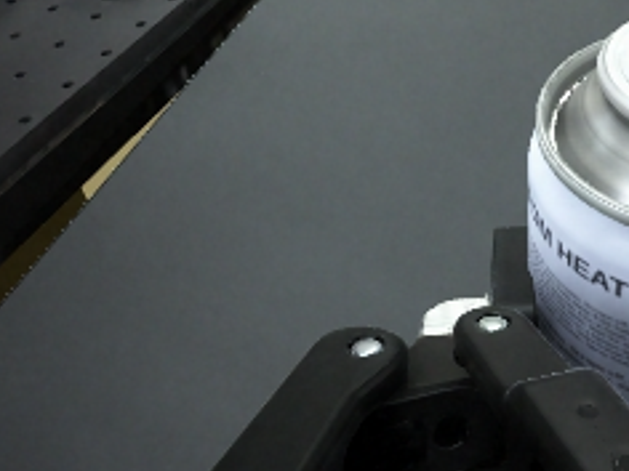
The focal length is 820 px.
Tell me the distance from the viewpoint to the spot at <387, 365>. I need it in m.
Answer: 0.115 m, roughly.
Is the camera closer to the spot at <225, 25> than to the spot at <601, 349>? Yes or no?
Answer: No
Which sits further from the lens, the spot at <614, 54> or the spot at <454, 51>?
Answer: The spot at <454, 51>, I'd say.
